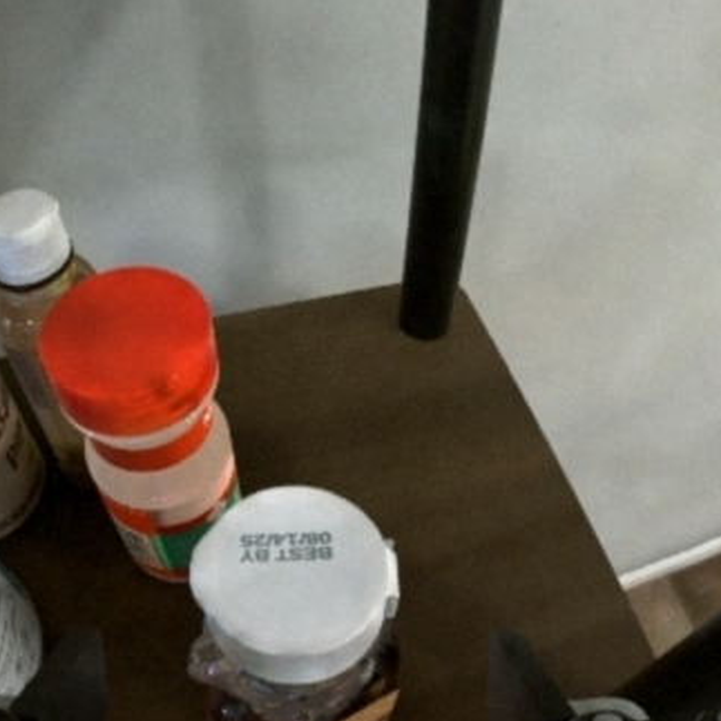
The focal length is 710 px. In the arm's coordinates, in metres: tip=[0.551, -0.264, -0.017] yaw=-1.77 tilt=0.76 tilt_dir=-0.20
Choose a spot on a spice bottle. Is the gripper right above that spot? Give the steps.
Spice bottle: at (186, 496)
Going straight down, the gripper lands at: (299, 702)
Offset right in the picture ≈ -0.039 m
Offset up in the picture ≈ 0.071 m
Picture right, in the arm's axes = (cos(yaw), sin(yaw)) = (cos(-1.77), sin(-1.77)) = (-0.198, -0.980)
Picture up, in the arm's axes = (-sin(yaw), cos(yaw)) = (0.980, -0.198)
Move = offset right * picture right + offset up * picture up = -0.039 * (-0.198, -0.980) + 0.071 * (0.980, -0.198) = (0.077, 0.024) m
Target = tip + move = (0.551, -0.264) + (0.077, 0.024) = (0.628, -0.240) m
Distance to move = sqrt(0.077^2 + 0.024^2) = 0.081 m
Lined up (within 0.02 m)? 0.081 >= 0.02, so no
